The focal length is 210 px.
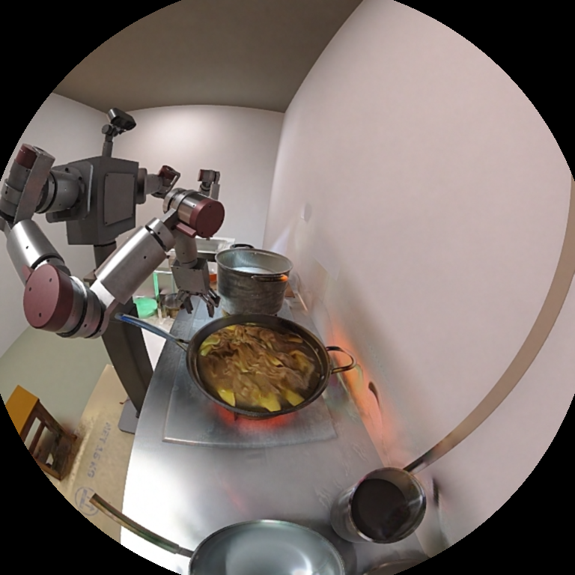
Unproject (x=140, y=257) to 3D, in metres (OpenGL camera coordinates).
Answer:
(-0.213, 0.043, -0.253)

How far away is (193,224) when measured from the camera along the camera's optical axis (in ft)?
0.957

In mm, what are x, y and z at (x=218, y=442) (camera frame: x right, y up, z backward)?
(-157, -357, -375)

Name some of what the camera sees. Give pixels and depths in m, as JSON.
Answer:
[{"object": "metal container", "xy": [359, 513], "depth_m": 0.214}, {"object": "metal pan", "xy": [272, 525], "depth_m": 0.192}, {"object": "black wok", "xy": [306, 335], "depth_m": 0.581}]

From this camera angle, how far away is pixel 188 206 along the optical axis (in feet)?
0.953

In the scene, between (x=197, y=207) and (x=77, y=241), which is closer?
(x=197, y=207)

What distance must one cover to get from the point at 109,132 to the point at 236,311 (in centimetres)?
81.7

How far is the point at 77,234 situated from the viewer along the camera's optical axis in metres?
0.423

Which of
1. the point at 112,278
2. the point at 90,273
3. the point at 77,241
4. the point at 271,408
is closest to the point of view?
the point at 112,278

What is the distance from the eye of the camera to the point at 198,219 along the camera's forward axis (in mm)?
288

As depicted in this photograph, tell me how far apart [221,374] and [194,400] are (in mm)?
160

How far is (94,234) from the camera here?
0.444 metres

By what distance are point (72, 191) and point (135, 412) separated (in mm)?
1287

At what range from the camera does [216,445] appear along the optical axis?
0.369 m

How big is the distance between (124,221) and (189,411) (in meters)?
0.688

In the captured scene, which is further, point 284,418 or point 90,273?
point 90,273

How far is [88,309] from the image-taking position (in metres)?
0.181

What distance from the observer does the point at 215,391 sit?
0.367 meters
